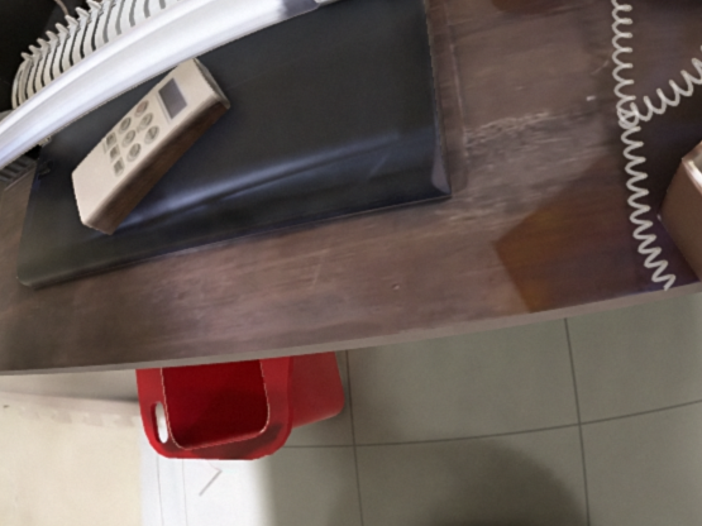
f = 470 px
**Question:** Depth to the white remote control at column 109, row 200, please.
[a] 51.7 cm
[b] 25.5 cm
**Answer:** b

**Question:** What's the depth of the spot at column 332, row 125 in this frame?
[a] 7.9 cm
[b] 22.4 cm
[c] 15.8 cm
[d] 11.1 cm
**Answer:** b

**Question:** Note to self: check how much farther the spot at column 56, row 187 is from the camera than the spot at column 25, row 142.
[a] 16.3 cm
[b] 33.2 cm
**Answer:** a

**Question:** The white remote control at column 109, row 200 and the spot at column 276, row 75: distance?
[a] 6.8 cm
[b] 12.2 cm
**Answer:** b

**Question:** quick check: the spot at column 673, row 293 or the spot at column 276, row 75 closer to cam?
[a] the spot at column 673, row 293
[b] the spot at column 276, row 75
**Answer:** a

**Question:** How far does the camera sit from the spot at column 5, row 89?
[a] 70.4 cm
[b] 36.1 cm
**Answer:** b

